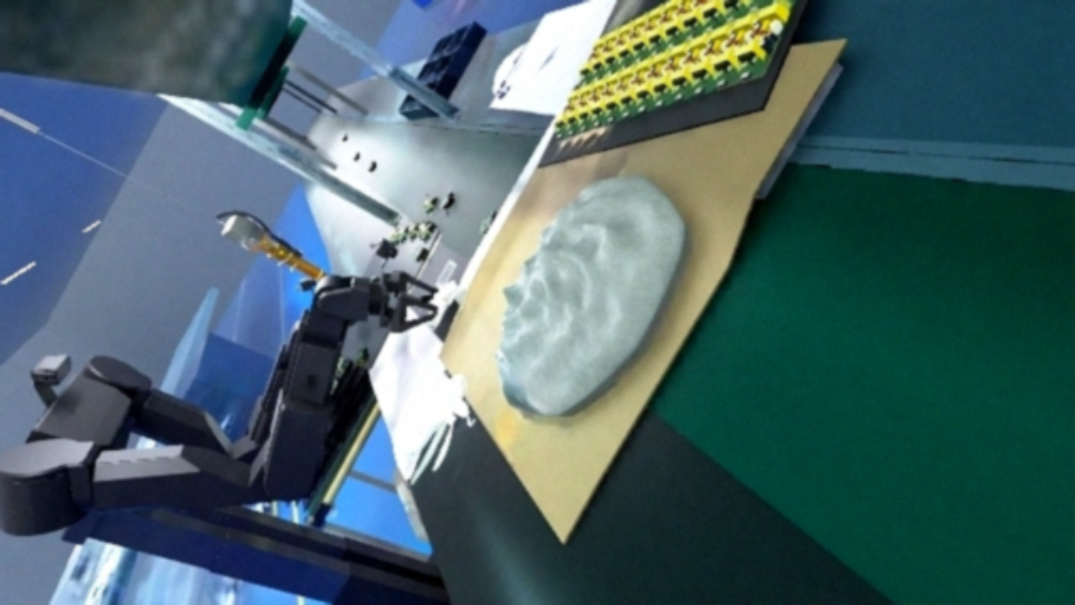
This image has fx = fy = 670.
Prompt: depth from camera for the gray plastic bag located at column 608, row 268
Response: Close to 69.5 centimeters.

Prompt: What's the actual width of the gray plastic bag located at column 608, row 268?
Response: 29.0 centimeters, roughly.

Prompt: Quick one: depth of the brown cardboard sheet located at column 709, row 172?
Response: The camera is 69.5 centimeters from the brown cardboard sheet located at column 709, row 172.

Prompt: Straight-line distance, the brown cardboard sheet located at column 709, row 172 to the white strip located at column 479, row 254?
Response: I get 54.1 centimeters.

